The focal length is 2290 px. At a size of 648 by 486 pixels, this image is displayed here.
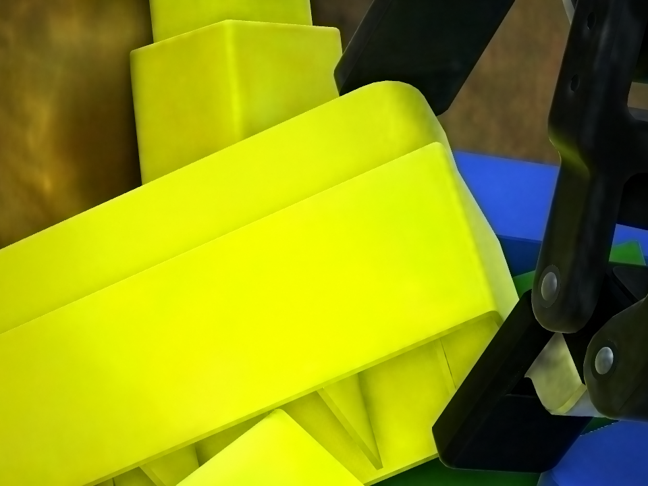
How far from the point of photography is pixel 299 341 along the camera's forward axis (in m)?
0.37

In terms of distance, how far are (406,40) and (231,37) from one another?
5.4cm

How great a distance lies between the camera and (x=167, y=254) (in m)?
0.39

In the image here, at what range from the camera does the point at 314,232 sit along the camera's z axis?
15.01 inches

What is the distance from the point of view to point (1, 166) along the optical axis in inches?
17.01

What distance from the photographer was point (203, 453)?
403 millimetres

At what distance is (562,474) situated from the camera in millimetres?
369

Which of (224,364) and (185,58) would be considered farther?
(185,58)

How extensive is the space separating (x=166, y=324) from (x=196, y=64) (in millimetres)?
85

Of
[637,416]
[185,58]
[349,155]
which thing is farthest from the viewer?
[185,58]

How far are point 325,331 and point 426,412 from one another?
31 mm

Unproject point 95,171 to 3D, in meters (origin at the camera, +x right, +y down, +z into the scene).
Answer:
(-0.046, -0.014, 0.458)

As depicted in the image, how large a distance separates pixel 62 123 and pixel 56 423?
0.09 meters

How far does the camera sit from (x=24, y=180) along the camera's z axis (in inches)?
17.27

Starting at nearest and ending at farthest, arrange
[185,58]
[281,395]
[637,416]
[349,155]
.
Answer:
[637,416]
[281,395]
[349,155]
[185,58]

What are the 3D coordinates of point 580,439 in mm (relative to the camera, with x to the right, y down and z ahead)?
(42, 32, 378)

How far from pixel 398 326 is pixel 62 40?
121 millimetres

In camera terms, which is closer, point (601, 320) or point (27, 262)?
point (601, 320)

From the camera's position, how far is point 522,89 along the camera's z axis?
1.717 feet

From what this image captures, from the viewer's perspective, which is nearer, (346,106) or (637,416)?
(637,416)

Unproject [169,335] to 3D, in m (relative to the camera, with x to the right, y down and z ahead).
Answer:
(-0.026, 0.015, 0.381)

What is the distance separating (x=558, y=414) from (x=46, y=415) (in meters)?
0.09

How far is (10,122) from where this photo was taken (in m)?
0.44
